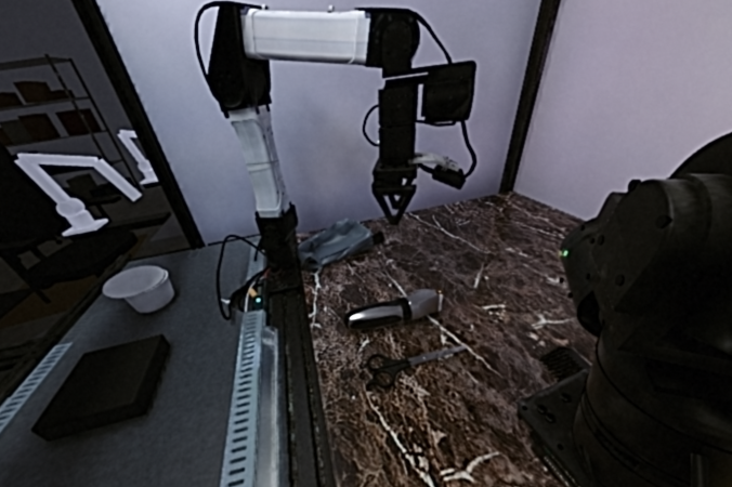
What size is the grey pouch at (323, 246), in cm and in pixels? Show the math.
Actual span ≈ 19.0 cm
Edge pixels: (298, 257), (367, 229)
Apparent span = √((367 − 298)² + (257 − 229)²) = 74 px
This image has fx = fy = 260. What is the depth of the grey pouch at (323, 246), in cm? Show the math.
Depth = focal length × actual span / apparent span = 260 × 19.0 / 74 = 66.8 cm
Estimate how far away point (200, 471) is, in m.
0.306
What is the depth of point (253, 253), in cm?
71.3
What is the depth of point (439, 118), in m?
0.372
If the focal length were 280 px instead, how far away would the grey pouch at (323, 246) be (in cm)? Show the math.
Depth = focal length × actual span / apparent span = 280 × 19.0 / 74 = 71.9 cm
